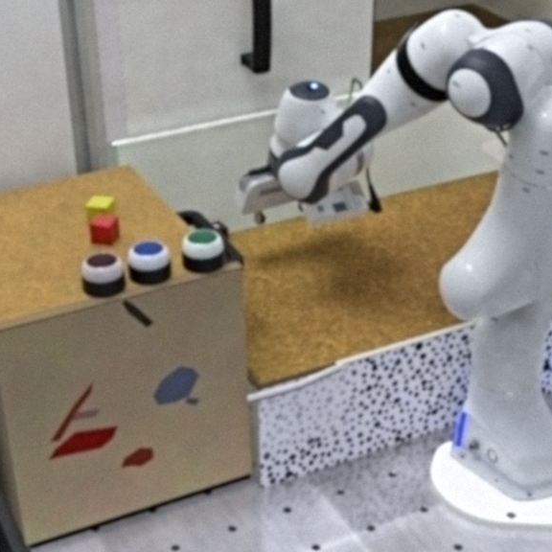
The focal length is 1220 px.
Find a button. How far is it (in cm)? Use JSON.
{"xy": [157, 265], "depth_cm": 176.3}
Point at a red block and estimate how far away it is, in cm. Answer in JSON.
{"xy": [108, 225], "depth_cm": 186.6}
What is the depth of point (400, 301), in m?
2.09
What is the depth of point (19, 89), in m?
2.00
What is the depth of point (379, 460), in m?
2.04
